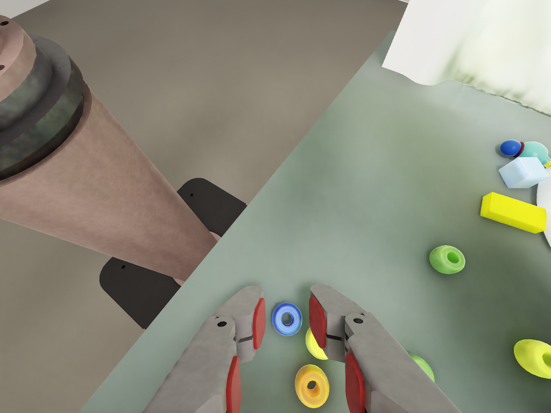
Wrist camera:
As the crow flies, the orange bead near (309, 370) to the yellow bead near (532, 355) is 19 centimetres.
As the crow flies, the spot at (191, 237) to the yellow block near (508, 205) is 49 centimetres.
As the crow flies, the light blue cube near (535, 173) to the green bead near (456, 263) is 16 centimetres.
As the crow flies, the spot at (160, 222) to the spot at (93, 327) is 87 centimetres.
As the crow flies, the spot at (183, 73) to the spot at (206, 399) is 182 centimetres.
